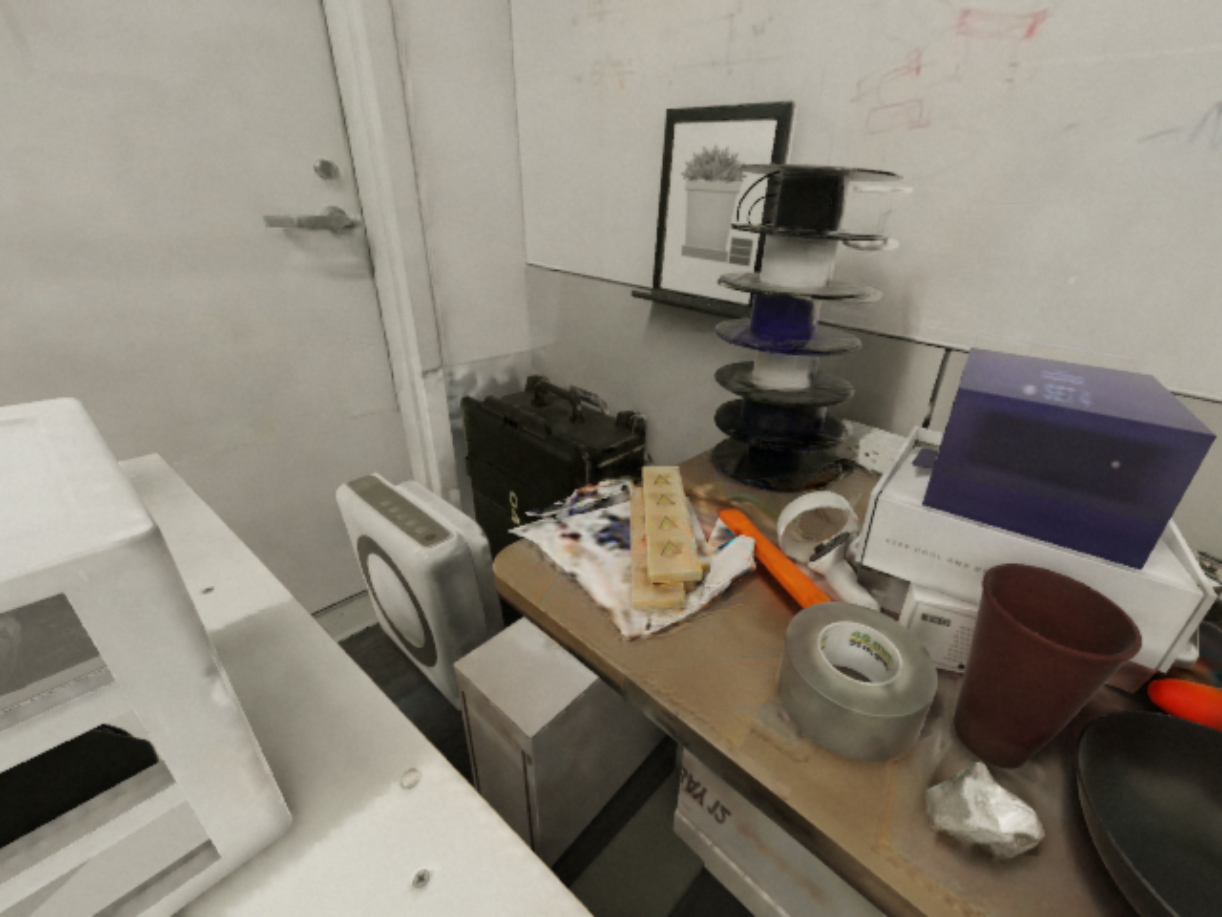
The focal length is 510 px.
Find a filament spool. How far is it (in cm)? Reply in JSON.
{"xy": [778, 375], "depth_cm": 71.7}
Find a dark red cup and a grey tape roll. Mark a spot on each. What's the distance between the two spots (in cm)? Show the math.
Dark red cup: at (1001, 709), depth ~ 35.4 cm
Grey tape roll: at (909, 686), depth ~ 38.1 cm
Difference in the image plane ~ 5.2 cm
Depth difference = 38.1 - 35.4 = 2.7 cm
Distance = sqrt(difference in the image plane**2 + depth difference**2) = sqrt(5.2**2 + 2.7**2) = 5.9 cm
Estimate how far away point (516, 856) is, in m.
0.24
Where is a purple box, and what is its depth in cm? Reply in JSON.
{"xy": [1100, 467], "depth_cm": 36.0}
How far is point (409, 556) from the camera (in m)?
0.98
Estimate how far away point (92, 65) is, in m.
0.83
